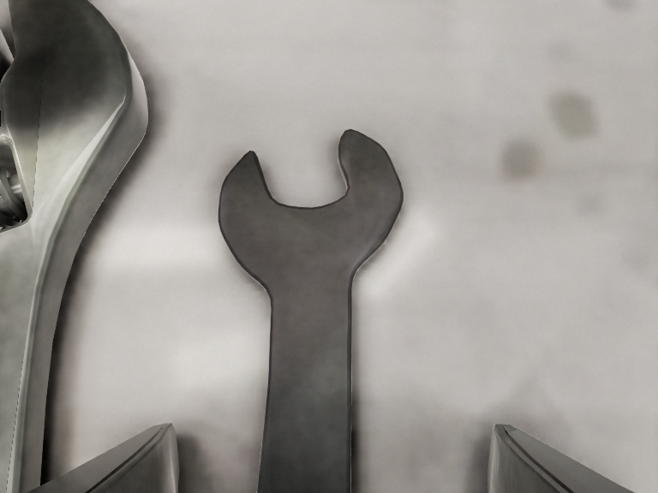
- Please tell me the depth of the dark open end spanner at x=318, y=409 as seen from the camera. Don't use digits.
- ninety-five millimetres
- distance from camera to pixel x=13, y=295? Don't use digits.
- ninety-three millimetres
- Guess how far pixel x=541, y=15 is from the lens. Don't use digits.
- one hundred twenty-four millimetres
